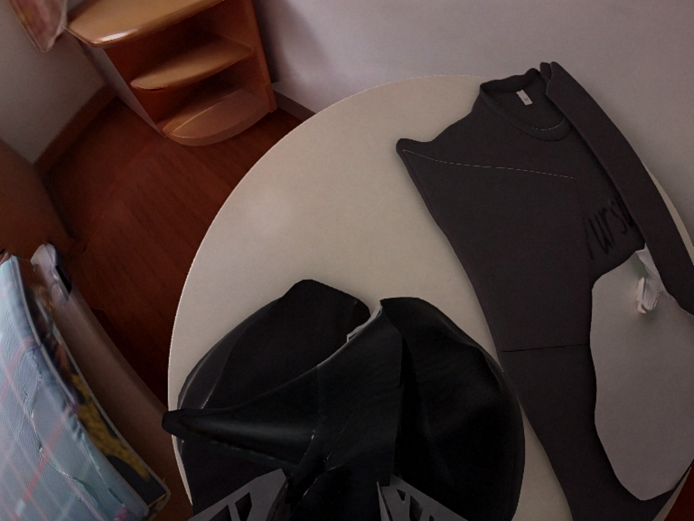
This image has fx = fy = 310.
<question>I need the approach-axis distance from the fingertips to the light grey cloth at (636,375). Reply in plain English.</question>
<answer>That'd be 5.3 inches.</answer>
<question>Compute the lateral displacement of the light grey cloth at (636,375) from the center of the fingertips. Reply in plain English.</question>
<answer>For the light grey cloth at (636,375): 13.2 inches right.</answer>
